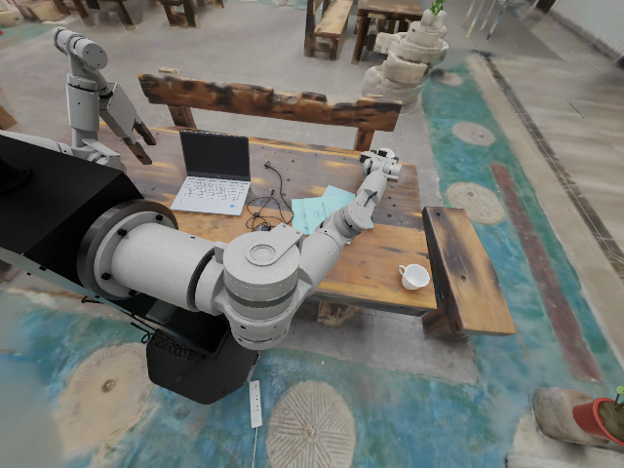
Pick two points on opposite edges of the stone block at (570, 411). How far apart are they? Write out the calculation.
Actual span ≈ 23.5 cm
Endpoints: (566, 441), (574, 390)
Span in the image = √((574 − 566)² + (441 − 390)²) = 52 px
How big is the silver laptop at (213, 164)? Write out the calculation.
Actual span ≈ 36.9 cm
Endpoints: (209, 213), (216, 133)
Span in the image = √((216 − 209)² + (213 − 133)²) = 80 px
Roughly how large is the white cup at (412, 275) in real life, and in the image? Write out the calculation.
Actual span ≈ 9.7 cm
Endpoints: (401, 279), (426, 271)
Span in the image = √((426 − 401)² + (279 − 271)²) = 26 px
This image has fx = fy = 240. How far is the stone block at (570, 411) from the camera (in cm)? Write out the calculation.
Depth = focal length × actual span / span in the image = 240 × 23.5 / 52 = 108.5 cm
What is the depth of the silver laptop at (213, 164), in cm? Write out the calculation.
Depth = focal length × actual span / span in the image = 240 × 36.9 / 80 = 110.7 cm
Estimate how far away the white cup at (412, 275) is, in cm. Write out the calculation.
Depth = focal length × actual span / span in the image = 240 × 9.7 / 26 = 89.5 cm
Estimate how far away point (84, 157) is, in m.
0.776
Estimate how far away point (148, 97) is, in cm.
181.7
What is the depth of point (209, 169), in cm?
117.6
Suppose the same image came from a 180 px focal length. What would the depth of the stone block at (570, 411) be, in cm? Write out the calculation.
Depth = focal length × actual span / span in the image = 180 × 23.5 / 52 = 81.3 cm
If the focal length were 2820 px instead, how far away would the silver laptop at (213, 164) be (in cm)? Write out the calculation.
Depth = focal length × actual span / span in the image = 2820 × 36.9 / 80 = 1300.7 cm
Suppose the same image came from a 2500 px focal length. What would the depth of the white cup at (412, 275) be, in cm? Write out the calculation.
Depth = focal length × actual span / span in the image = 2500 × 9.7 / 26 = 932.7 cm
